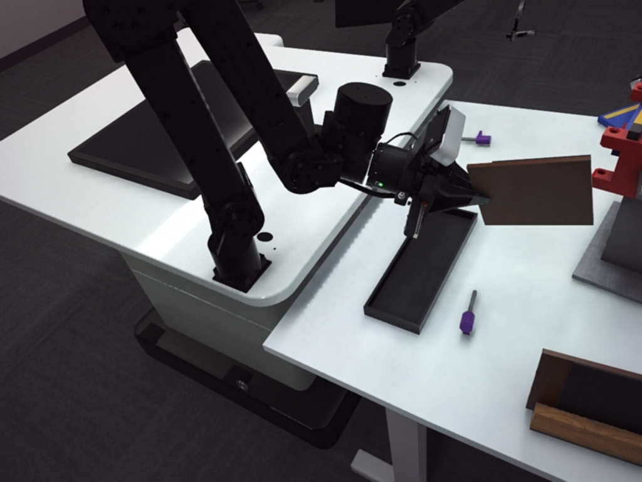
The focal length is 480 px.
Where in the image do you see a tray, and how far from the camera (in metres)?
(410,310), 0.682 metres

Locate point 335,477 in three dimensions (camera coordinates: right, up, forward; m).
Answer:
(0.036, -0.583, 1.195)

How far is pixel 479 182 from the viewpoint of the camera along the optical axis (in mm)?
575

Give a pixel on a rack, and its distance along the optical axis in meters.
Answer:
[600,436], 0.497 meters

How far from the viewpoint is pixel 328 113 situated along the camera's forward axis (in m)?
0.577

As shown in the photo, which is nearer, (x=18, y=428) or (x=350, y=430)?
(x=350, y=430)

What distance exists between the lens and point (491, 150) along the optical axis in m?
0.922

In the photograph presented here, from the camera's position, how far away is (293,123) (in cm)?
52.5

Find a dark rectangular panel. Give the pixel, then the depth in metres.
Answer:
[547,186], 0.545 metres

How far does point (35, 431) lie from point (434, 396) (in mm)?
1324

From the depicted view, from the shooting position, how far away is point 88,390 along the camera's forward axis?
1485 mm

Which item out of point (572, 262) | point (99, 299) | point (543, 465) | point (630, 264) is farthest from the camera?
point (99, 299)

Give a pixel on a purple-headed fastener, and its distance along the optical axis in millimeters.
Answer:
[465, 319], 617 millimeters

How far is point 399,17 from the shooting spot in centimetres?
91.8

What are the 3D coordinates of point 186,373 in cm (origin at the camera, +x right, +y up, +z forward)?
(-40.1, -39.3, 144.1)

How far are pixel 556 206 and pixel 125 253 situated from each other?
1.034m

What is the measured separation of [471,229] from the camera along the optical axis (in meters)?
0.767

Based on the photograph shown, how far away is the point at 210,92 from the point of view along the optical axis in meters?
1.054

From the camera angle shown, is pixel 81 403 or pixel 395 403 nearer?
pixel 395 403

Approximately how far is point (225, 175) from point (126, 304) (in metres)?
1.348

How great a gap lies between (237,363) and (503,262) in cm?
85.8
